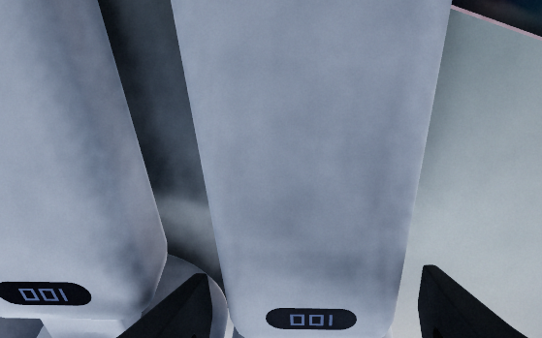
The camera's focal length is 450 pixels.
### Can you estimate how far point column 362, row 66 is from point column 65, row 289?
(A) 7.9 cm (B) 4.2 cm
A

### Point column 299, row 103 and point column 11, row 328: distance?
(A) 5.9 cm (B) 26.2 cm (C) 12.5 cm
C

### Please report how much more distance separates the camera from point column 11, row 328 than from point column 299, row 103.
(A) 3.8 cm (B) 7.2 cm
B

